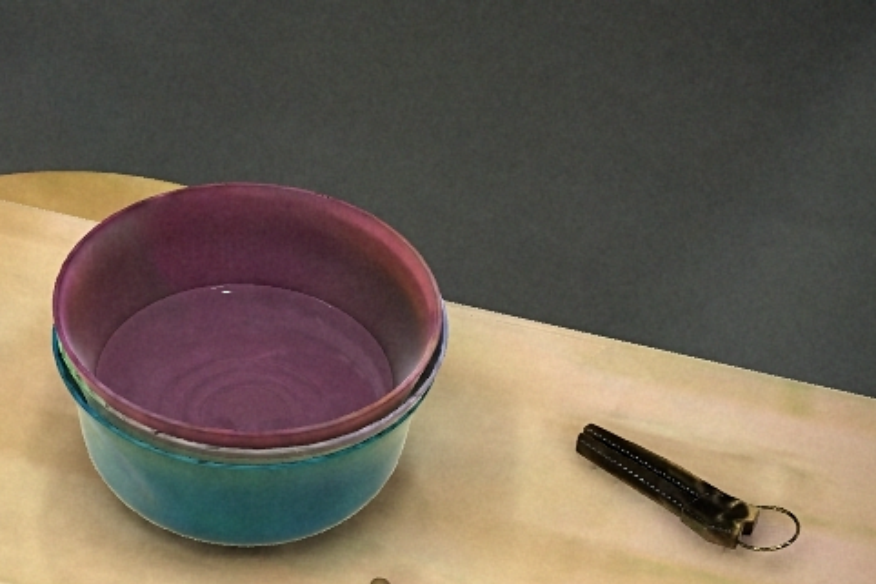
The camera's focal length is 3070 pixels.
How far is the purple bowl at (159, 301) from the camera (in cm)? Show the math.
Actual span ≈ 12.1 cm
Edges: (53, 315), (442, 315)
Apparent span = 442 - 53 = 389 px
Distance = focal length * actual span / apparent span = 3070 * 12.1 / 389 = 95.5 cm
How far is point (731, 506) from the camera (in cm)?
97.1
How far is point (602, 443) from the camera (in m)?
0.99
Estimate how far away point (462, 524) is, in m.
0.97
